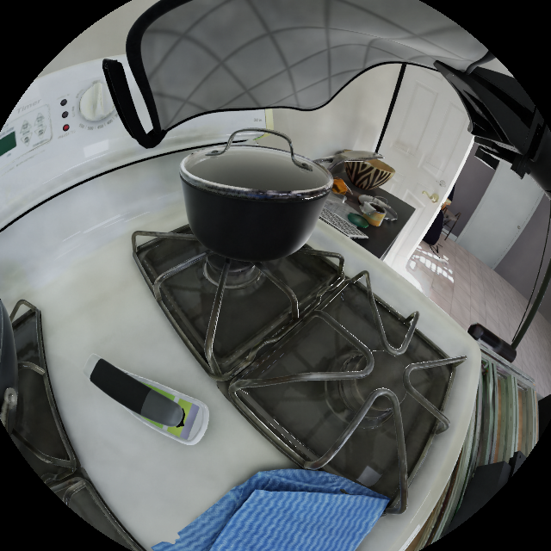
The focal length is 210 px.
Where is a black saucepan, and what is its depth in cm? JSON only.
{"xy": [238, 222], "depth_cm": 17.6}
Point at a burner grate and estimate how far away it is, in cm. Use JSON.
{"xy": [37, 318], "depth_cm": 14.8}
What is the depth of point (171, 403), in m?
0.099
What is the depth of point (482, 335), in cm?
38.1
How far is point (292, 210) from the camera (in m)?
0.175
